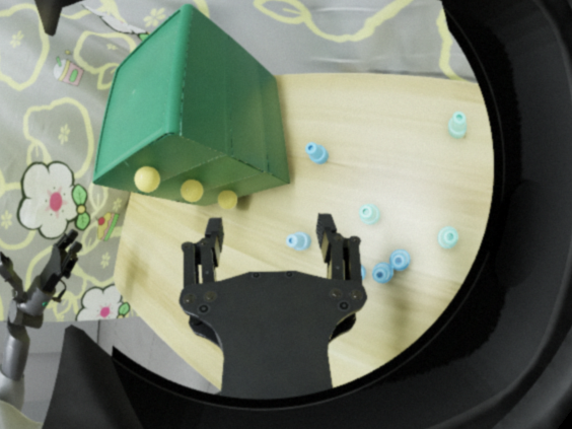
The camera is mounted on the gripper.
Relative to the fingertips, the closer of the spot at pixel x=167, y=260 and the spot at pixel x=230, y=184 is the spot at pixel x=230, y=184.
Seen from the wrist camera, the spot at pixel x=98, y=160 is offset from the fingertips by 232 mm left.
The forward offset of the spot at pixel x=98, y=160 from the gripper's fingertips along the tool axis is 152 mm.
